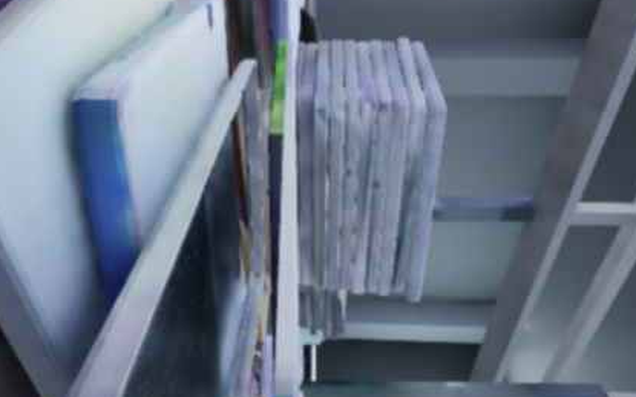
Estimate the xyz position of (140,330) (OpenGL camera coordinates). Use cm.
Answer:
(-3.9, -2.9, -12.2)

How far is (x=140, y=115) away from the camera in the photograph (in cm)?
14.9

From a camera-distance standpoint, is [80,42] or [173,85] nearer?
[80,42]

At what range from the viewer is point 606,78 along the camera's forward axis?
846 millimetres

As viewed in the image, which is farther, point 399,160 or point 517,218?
point 517,218

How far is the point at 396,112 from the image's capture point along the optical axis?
19.54 inches

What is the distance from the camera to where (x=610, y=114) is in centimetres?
85.8

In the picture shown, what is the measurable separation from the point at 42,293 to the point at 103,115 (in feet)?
0.146

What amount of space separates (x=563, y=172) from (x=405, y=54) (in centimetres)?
55.9

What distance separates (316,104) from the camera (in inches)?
19.83

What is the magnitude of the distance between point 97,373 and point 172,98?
0.319 ft

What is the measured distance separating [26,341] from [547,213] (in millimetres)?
1063

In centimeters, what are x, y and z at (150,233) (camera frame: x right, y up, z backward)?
(-5.0, -1.0, -16.3)

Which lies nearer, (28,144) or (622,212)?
(28,144)

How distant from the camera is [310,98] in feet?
1.718

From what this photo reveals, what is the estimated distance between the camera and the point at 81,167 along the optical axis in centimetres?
14.2

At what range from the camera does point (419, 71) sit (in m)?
0.544
